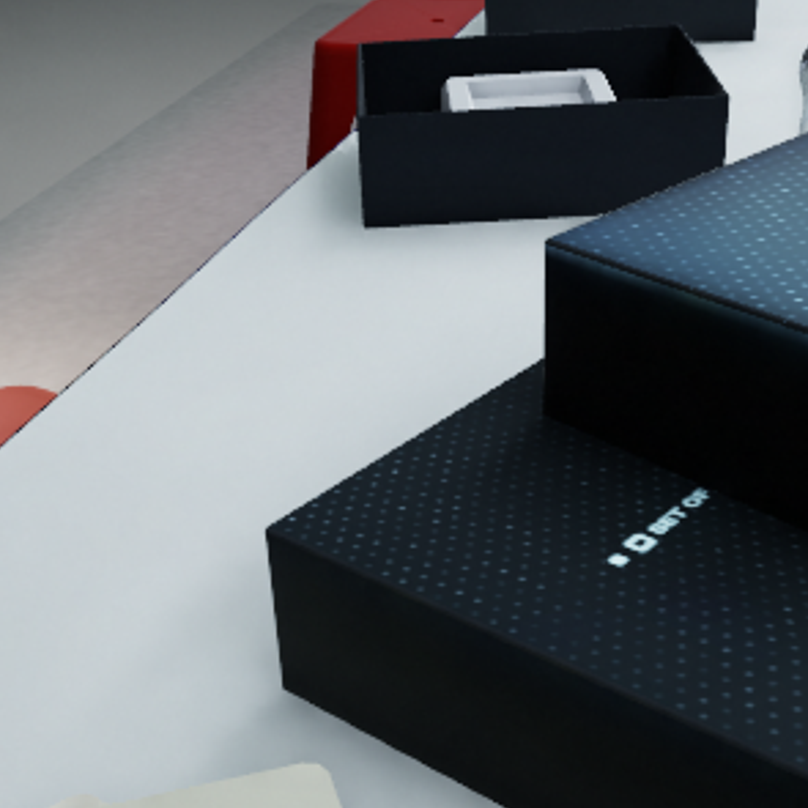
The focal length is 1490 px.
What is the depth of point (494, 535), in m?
0.377
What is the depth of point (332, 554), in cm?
37.4
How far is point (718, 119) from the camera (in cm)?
67.4
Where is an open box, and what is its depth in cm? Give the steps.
Location: (661, 110)
Edge pixels: (356, 136), (727, 114)
Size in pixels = sqrt((727 - 356)**2 + (136 - 114)**2) = 372 px
Real size ~ 16.8 cm
Depth = focal length * real size / size in pixels = 1490 * 16.8 / 372 = 67.3 cm
